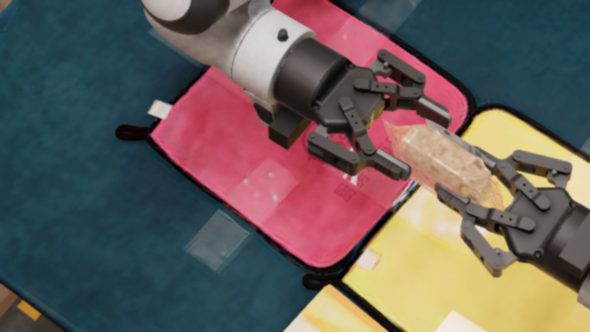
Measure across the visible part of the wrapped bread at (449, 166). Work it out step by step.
Actual span ≈ 13.6 cm
Endpoints: (384, 126), (503, 200)
Span in the image = √((503 - 384)² + (200 - 126)²) = 140 px
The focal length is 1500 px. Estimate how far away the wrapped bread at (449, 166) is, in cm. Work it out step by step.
Distance = focal length · actual span / span in the image = 1500 · 13.6 / 140 = 145.7 cm
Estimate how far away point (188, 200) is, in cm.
172.1
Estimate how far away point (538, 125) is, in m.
1.715
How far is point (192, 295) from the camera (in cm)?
167.4
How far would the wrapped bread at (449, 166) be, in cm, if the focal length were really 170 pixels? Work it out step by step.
Distance = focal length · actual span / span in the image = 170 · 13.6 / 140 = 16.5 cm
